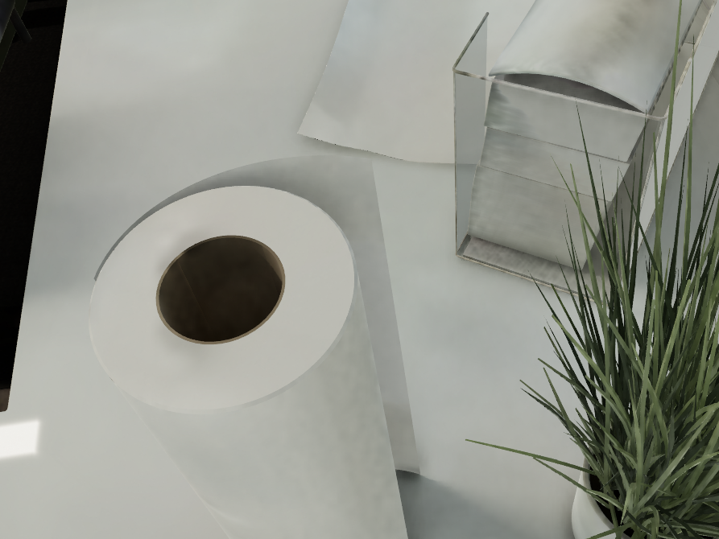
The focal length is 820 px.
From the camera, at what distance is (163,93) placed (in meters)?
0.745

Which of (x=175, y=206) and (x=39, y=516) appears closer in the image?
(x=175, y=206)

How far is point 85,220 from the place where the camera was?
2.178ft

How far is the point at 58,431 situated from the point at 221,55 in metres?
0.386

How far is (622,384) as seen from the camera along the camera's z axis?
0.366 metres

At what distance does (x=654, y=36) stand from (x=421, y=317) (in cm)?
23.1

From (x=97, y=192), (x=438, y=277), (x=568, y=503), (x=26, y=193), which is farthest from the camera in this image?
(x=26, y=193)

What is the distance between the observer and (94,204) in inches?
26.51

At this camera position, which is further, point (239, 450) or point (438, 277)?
point (438, 277)

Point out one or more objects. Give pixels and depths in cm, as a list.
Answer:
- white paper towel roll (256, 274): 28.5 cm
- green plant (673, 452): 32.6 cm

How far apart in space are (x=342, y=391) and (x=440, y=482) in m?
0.266

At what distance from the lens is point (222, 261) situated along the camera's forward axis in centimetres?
28.0

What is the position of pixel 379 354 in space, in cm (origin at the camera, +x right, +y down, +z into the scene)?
(0.9, 4.1, 39.7)

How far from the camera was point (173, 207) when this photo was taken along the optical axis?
0.920 ft

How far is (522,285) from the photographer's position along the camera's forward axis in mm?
583

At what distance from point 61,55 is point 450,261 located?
457 mm

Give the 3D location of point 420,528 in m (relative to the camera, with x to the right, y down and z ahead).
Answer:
(0.036, 0.154, 0.491)

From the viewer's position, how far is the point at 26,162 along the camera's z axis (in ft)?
6.401
